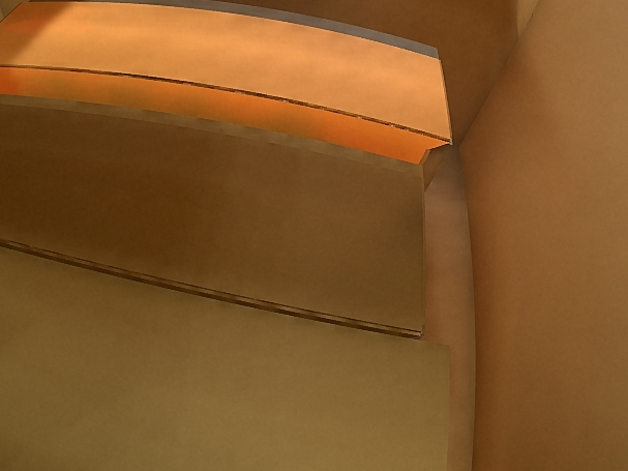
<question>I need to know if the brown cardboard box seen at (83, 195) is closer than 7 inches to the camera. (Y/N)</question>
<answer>Y.</answer>
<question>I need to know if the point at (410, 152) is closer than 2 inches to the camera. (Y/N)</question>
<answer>N.</answer>
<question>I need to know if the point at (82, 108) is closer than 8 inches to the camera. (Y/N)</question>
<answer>Y.</answer>
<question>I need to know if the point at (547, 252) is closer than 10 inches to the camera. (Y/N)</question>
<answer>Y.</answer>
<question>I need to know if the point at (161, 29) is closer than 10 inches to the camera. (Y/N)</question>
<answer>Y.</answer>
